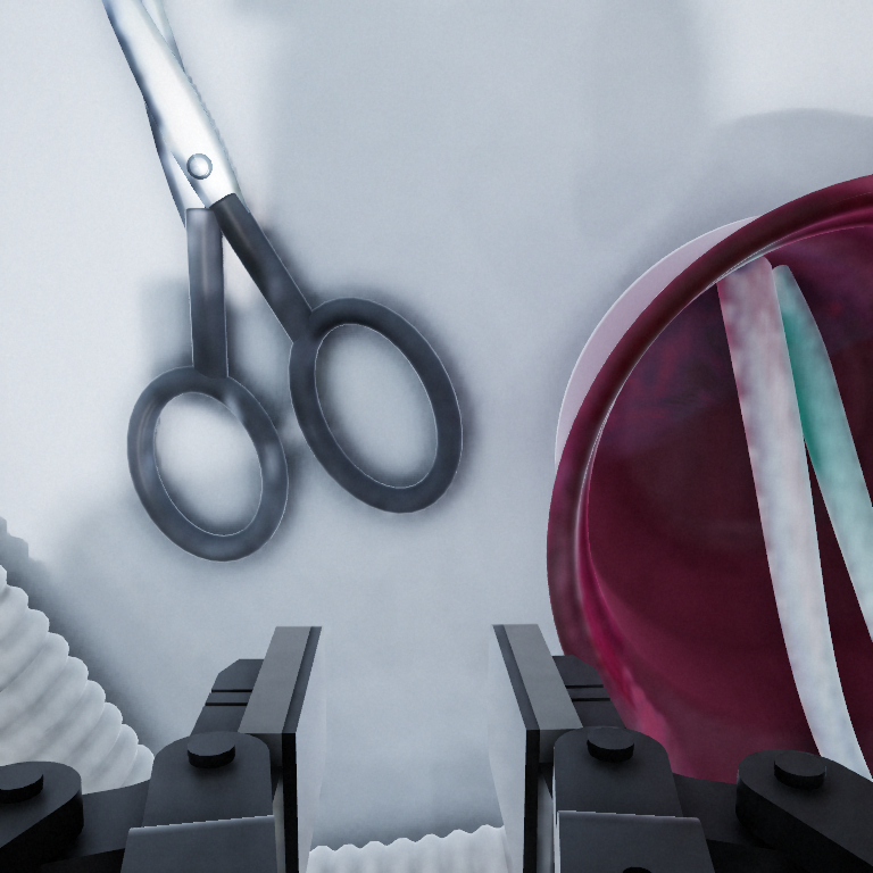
gripper advance to level with the scissors at (202, 209): 11.0 cm
gripper-frame offset to the white toothbrush at (775, 492): right by 8.0 cm, up by 1.3 cm, forward by 7.3 cm
point (326, 420) distance to camera: 26.4 cm
fingertips to point (649, 49) along approach axis: 11.5 cm
gripper-frame offset to point (150, 504): left by 6.2 cm, up by 0.1 cm, forward by 11.5 cm
lateral and vertical end effector move to point (326, 420): left by 1.9 cm, up by 2.1 cm
up/down move to align with the scissors at (202, 209) (tool frame): up by 7.3 cm
gripper-frame in-plane end effector move to point (649, 49): right by 5.9 cm, up by 11.0 cm
